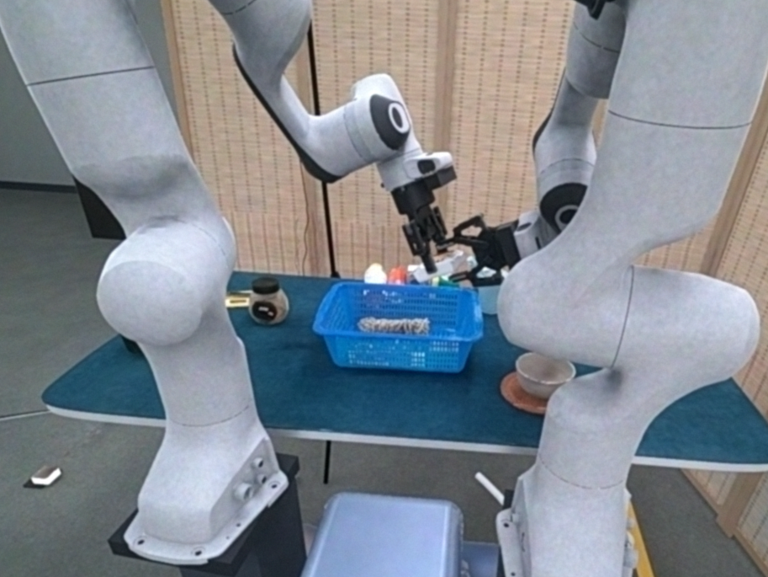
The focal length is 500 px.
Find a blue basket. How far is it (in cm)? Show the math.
Location: (330, 323)
Edges: (314, 322), (482, 331)
Span in pixels = √((482 - 314)² + (331 - 322)²) = 168 px
Actual span ≈ 34.6 cm
Distance = focal length · actual span / span in pixels = 500 · 34.6 / 168 = 103.0 cm
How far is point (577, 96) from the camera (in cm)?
70.4
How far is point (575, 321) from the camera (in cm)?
47.6
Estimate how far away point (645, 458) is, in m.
0.885
